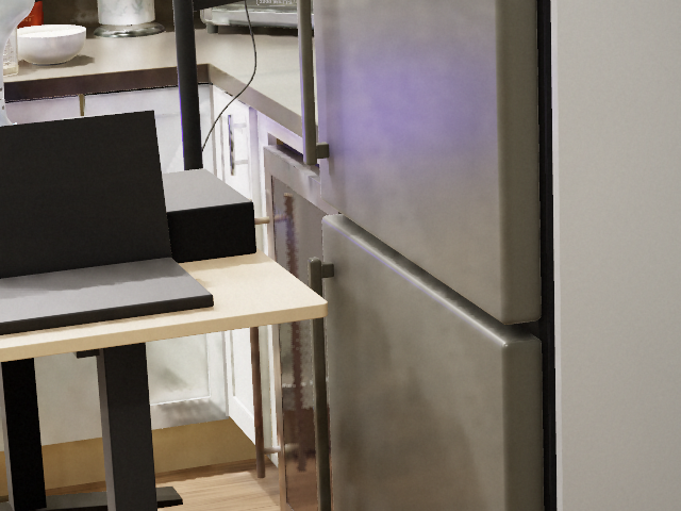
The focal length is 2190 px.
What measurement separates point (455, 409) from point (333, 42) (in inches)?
27.92

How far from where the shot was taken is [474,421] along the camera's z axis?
3200 mm

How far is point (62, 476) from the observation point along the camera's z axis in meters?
4.856

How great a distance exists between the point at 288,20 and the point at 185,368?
2.678ft

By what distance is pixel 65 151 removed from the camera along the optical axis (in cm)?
346.2

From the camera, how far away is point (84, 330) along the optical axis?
125.94 inches

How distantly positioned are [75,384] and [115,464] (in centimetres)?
144.6

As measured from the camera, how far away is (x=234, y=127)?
14.571 ft

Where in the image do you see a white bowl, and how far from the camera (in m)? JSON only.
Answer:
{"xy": [72, 45], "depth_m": 4.666}

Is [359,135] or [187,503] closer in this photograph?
[359,135]

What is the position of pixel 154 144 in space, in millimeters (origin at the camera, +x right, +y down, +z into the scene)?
(-297, -178, 3506)

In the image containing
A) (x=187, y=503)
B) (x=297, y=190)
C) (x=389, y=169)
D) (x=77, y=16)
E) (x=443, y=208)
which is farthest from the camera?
(x=77, y=16)

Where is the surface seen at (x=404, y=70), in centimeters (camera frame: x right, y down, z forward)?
(9.7, -27.9, 331.0)

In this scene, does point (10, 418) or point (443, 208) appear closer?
point (443, 208)

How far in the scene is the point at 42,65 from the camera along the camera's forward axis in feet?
15.396

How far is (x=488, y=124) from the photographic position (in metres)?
3.008

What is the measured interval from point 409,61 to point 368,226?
1.225ft

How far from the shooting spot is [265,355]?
14.963 ft
